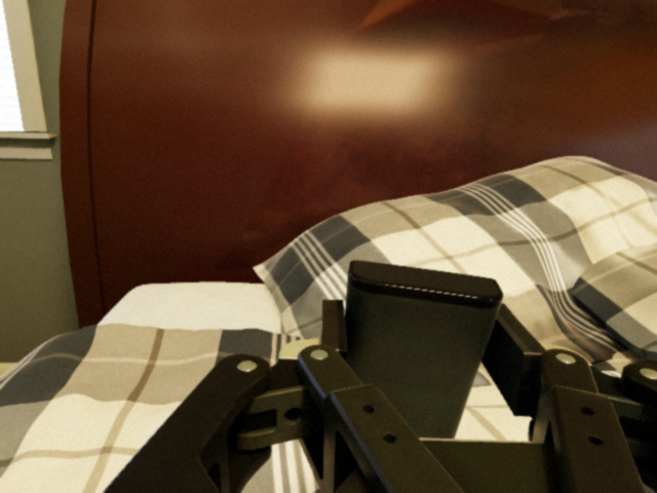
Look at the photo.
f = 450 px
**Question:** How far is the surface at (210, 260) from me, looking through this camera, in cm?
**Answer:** 96 centimeters.

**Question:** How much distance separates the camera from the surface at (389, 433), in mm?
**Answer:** 85 millimeters.

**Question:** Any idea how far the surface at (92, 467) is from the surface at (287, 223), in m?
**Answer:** 0.64 meters.

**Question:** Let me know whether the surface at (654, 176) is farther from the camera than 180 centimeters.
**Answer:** No.

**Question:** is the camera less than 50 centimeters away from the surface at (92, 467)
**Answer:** Yes.

